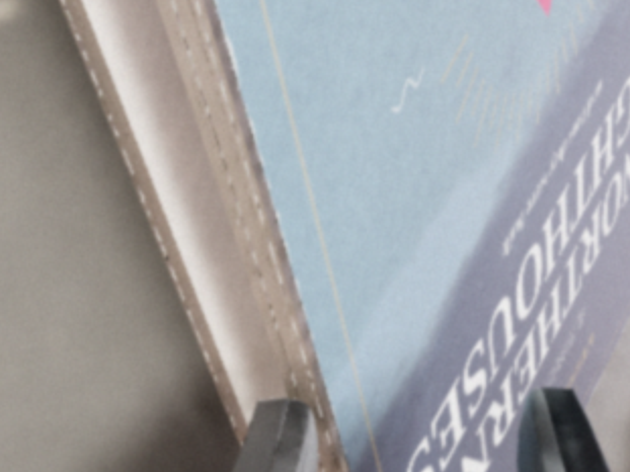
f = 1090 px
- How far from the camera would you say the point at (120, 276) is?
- Roughly 12.0 cm
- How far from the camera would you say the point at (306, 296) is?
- Roughly 11.6 cm
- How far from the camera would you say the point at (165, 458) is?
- Roughly 13.5 cm
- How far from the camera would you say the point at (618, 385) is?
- Roughly 35.9 cm
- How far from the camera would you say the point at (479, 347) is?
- Roughly 17.0 cm
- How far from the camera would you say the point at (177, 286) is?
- Roughly 12.8 cm
